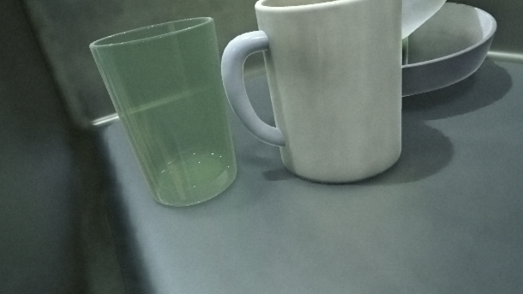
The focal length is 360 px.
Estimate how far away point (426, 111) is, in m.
0.27
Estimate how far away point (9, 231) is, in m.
0.09
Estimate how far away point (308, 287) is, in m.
0.14
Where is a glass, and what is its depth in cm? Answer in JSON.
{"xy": [151, 63], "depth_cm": 17.4}
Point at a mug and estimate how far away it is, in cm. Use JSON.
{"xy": [325, 123], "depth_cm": 19.3}
